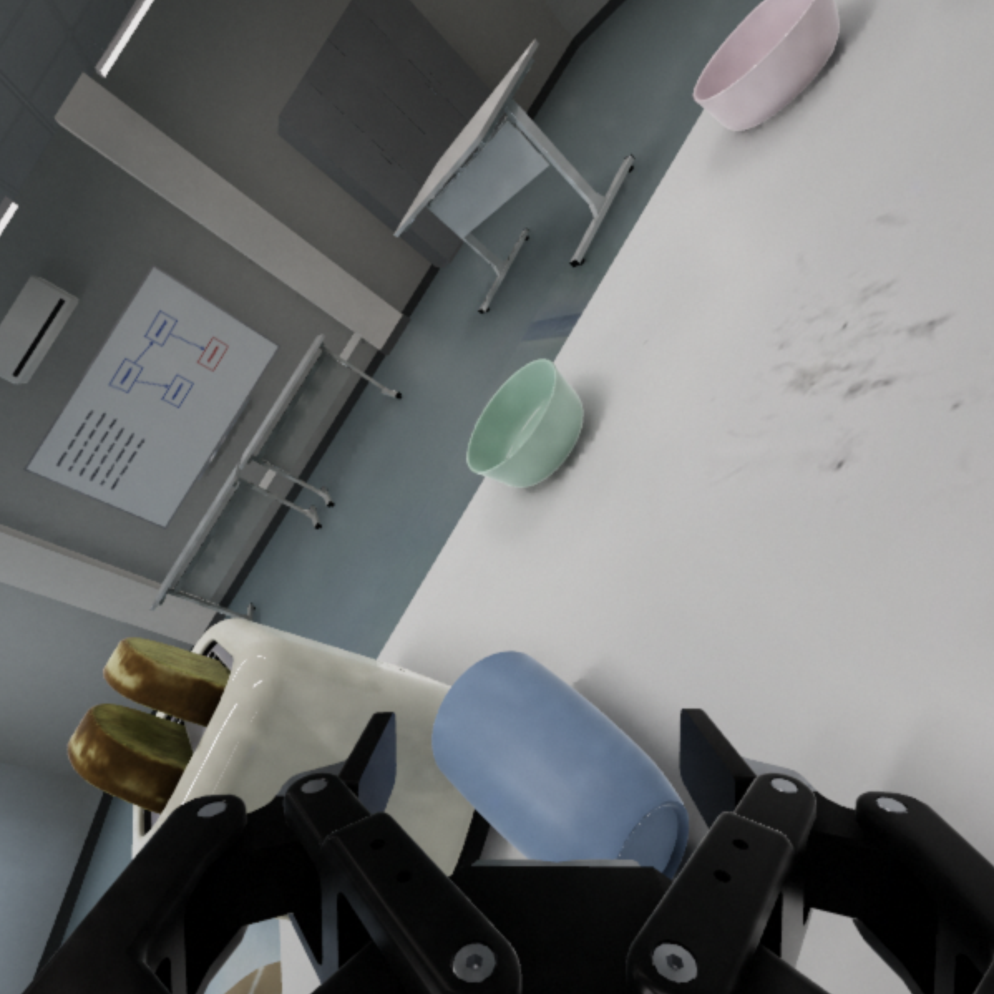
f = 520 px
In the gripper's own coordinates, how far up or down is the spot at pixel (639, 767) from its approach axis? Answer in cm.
down 3.8
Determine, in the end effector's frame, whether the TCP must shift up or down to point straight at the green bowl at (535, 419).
up
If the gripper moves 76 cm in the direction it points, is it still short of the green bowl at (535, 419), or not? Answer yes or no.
No.
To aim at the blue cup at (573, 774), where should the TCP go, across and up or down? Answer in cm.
right 1.7, down 3.9
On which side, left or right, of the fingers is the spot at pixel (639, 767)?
right
